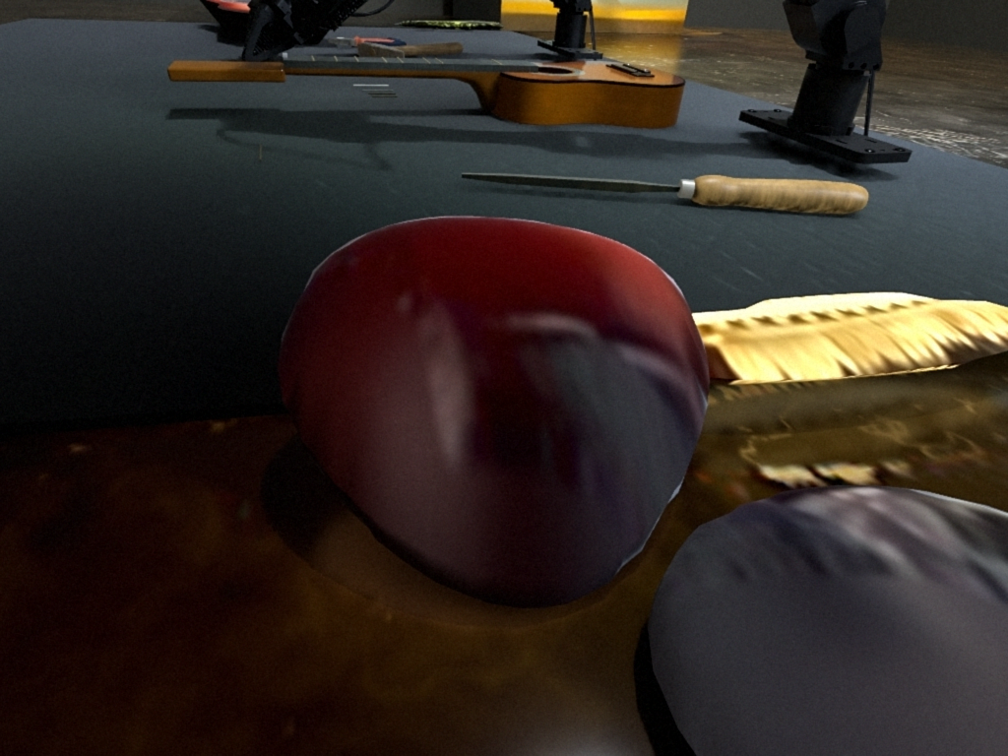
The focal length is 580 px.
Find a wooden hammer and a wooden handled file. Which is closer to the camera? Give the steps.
Wooden hammer: at (382, 52), depth: about 104.5 cm
Wooden handled file: at (781, 196), depth: about 47.6 cm
Compare the depths: 47.6 < 104.5
Closer to the camera: wooden handled file
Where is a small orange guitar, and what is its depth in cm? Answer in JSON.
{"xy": [546, 83], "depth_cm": 67.3}
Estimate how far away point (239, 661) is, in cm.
16.1
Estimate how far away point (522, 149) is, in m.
0.607
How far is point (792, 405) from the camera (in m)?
0.274
